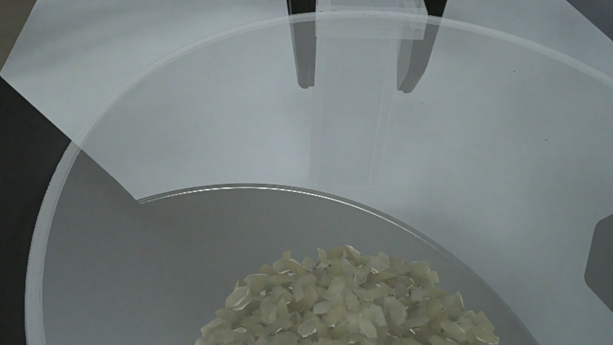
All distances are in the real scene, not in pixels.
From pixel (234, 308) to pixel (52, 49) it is 459 millimeters.
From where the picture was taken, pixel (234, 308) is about 93 millimeters away.
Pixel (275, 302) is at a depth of 95 millimeters.
